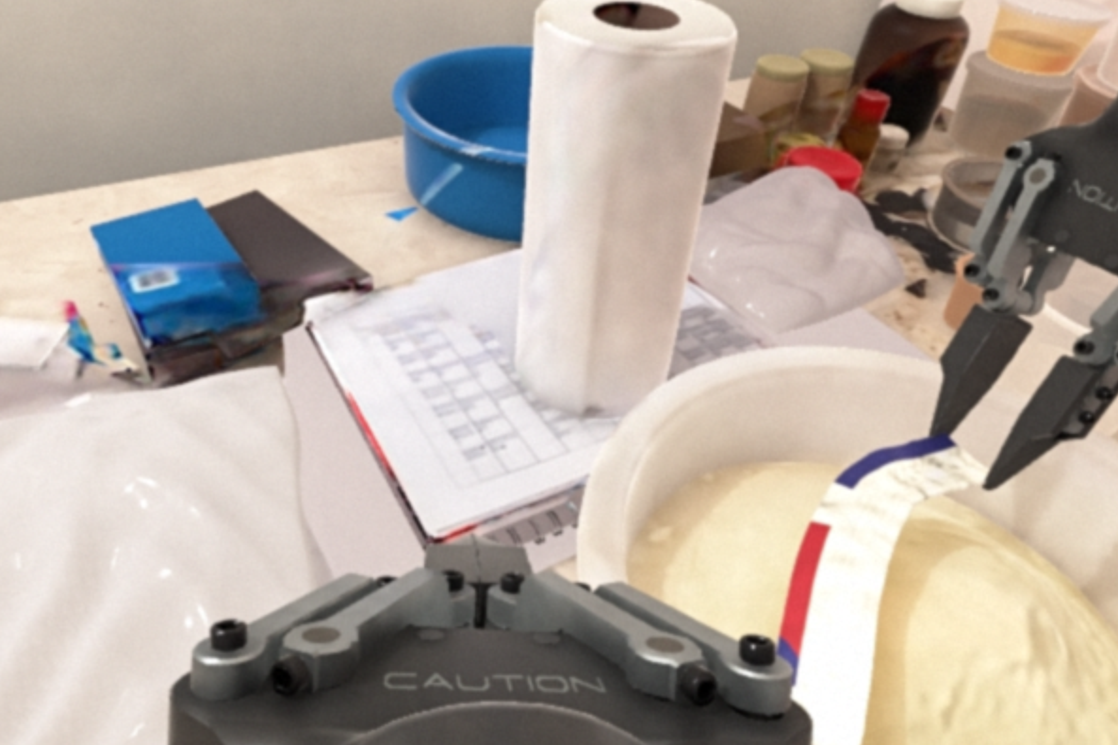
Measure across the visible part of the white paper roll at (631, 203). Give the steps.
Actual size ≈ 9.5 cm
Edge pixels: (526, 197), (701, 207)
Size in the image = sqrt((701 - 526)^2 + (207 - 197)^2) = 175 px
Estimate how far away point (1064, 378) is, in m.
0.280
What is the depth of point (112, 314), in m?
0.582
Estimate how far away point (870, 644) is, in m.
0.260
